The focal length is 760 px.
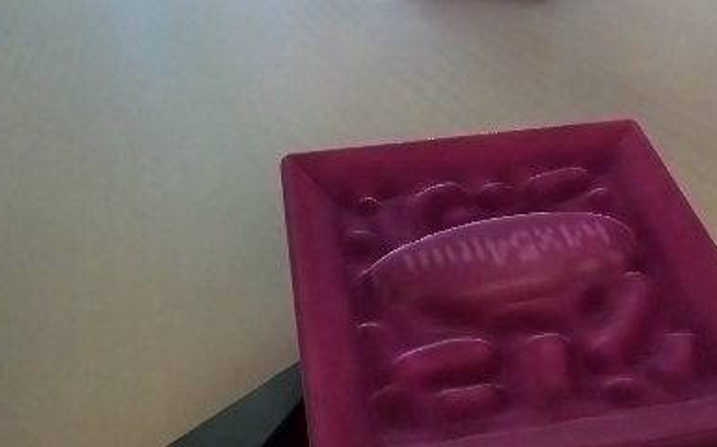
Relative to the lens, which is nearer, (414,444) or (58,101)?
(414,444)

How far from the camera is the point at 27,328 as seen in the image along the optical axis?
16.7cm

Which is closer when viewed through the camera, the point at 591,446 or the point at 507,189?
the point at 591,446

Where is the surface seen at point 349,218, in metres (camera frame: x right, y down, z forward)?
(-0.001, -0.001, 0.105)

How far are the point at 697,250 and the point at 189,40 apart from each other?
195 mm

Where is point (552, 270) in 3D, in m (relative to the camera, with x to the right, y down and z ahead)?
(0.024, 0.006, 0.092)

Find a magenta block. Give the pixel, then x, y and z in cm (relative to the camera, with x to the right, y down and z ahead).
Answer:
[462,336], at (1.2, 1.3, 8.8)

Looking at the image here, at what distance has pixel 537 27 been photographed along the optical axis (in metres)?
0.246

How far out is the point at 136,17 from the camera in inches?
10.29

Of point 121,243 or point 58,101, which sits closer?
point 121,243

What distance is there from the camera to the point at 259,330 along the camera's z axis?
0.533 ft

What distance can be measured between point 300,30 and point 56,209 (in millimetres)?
99

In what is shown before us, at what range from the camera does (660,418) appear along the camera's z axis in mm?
78

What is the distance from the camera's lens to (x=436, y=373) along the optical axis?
0.084 meters

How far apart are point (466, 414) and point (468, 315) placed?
14 mm

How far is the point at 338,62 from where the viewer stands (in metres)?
0.236

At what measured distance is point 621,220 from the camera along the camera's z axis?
0.101 m
